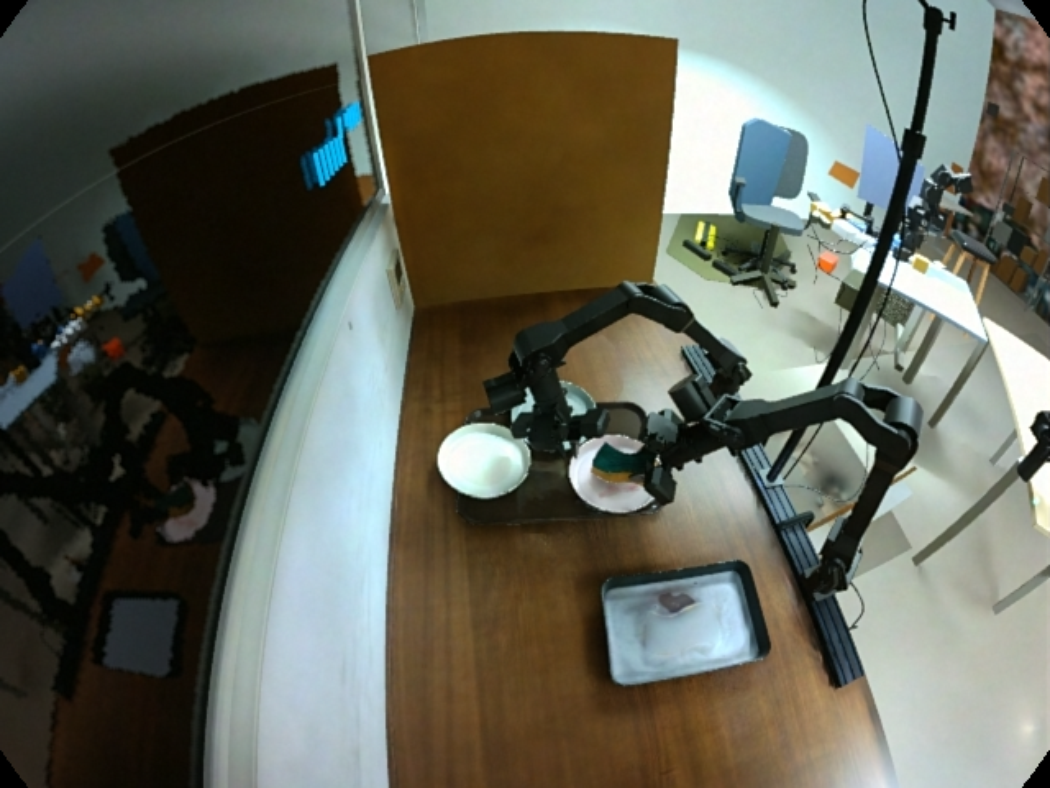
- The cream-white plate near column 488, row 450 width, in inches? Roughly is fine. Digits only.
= 7
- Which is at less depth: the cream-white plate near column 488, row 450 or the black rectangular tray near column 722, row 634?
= black rectangular tray
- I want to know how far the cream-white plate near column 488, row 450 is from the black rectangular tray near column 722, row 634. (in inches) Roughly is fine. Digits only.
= 23
